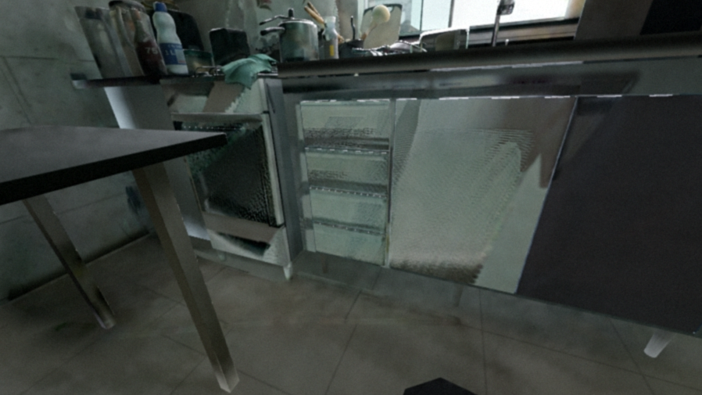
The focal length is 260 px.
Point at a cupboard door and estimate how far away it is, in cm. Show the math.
Pixel: (453, 165)
Edge pixels: (478, 285), (485, 97)
Apparent size = √((485 − 478)² + (285 − 97)²) = 188 px
Actual size ≈ 60.5 cm
Distance = focal length × actual size / apparent size = 260 × 60.5 / 188 = 83.7 cm
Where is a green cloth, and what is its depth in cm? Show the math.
Pixel: (233, 69)
Edge pixels: (225, 83), (274, 60)
Apparent size = √((274 − 225)² + (83 − 60)²) = 54 px
Actual size ≈ 18.8 cm
Distance = focal length × actual size / apparent size = 260 × 18.8 / 54 = 90.5 cm
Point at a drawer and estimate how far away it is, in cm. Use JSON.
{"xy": [331, 207], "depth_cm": 100.0}
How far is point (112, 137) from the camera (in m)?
0.57
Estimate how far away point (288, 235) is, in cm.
114.7
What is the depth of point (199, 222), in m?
1.56
